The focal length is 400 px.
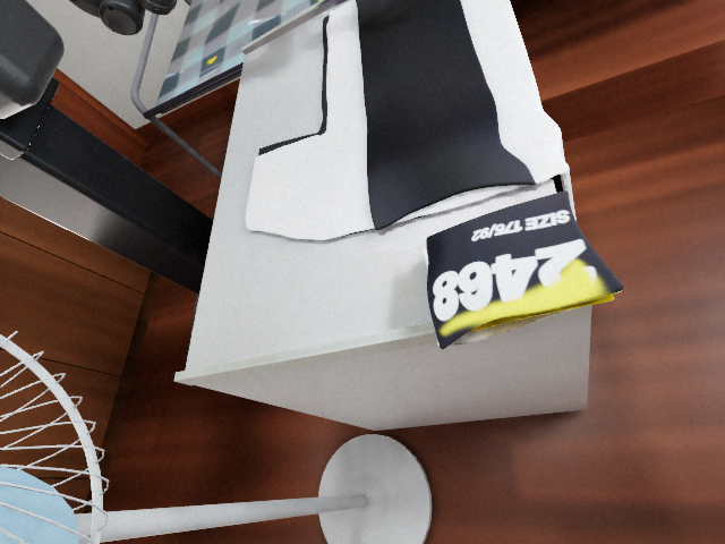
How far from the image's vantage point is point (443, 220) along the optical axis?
1.785 ft

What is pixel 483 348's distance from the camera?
53.1 centimetres

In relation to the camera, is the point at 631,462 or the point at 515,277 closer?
the point at 515,277

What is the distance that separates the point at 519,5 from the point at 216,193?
1586 millimetres

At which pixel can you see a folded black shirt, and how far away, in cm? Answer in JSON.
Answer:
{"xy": [503, 247], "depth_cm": 42.5}

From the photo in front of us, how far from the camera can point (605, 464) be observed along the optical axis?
93.9 centimetres

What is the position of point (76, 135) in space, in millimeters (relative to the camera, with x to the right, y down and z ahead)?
(-583, -278, 821)

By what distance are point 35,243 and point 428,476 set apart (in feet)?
5.35

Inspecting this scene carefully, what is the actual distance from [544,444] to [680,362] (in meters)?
0.38

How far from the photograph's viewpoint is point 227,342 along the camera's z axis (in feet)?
2.05

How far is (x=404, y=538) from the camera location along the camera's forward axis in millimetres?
1030

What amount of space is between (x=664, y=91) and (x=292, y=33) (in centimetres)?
105.9

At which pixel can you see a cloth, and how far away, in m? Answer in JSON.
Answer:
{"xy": [324, 40], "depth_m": 0.872}

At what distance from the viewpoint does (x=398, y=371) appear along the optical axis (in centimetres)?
61.7

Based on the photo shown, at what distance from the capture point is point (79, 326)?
5.303 feet

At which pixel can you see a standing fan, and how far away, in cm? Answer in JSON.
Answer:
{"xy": [363, 483], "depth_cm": 110.4}

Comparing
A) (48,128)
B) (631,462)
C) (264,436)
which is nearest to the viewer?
(48,128)

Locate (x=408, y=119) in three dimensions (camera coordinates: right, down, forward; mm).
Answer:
(72, -240, 634)

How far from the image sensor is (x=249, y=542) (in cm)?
123.9

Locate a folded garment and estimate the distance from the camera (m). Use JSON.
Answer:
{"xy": [468, 338], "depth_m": 0.417}

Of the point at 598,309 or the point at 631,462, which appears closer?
the point at 631,462
